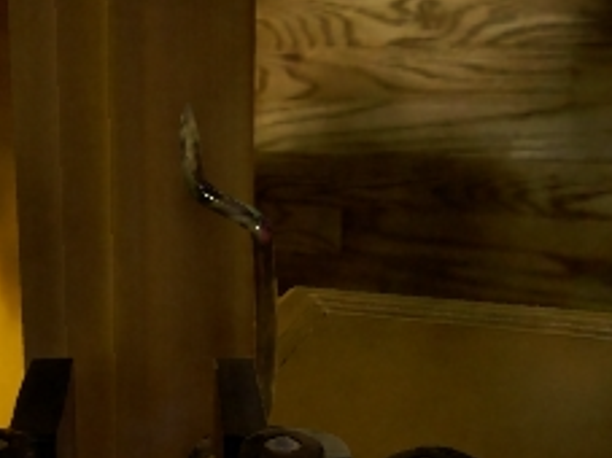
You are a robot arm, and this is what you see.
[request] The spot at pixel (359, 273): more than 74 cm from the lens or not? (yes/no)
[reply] Yes.
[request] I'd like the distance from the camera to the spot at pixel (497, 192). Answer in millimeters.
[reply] 1038 mm.
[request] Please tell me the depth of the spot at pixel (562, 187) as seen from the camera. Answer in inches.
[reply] 40.2 in.
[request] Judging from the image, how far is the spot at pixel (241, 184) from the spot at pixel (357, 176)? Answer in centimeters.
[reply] 75.9 cm.
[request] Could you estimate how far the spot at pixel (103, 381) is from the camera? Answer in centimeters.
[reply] 23.1 cm.
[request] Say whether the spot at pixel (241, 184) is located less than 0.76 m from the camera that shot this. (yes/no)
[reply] Yes.
